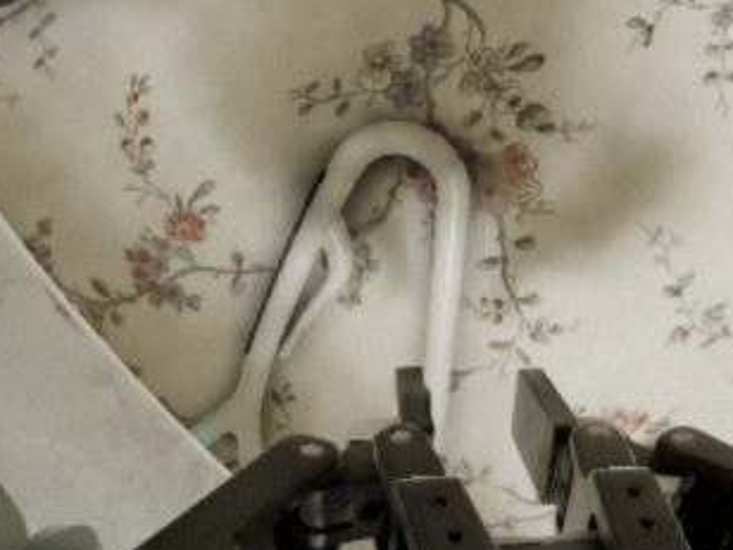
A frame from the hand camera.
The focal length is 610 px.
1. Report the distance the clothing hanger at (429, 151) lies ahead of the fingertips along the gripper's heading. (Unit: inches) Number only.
1.1
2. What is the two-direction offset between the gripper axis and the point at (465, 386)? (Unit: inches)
0.3 right and 0.8 down
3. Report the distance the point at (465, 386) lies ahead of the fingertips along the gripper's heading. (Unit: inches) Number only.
2.1
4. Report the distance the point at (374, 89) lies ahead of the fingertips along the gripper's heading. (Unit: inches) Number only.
1.3
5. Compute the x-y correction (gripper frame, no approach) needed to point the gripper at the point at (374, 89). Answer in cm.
2.5 left and 8.6 up
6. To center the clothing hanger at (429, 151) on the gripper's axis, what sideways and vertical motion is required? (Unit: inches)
0.4 left and 2.7 up
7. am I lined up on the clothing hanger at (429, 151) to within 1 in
no
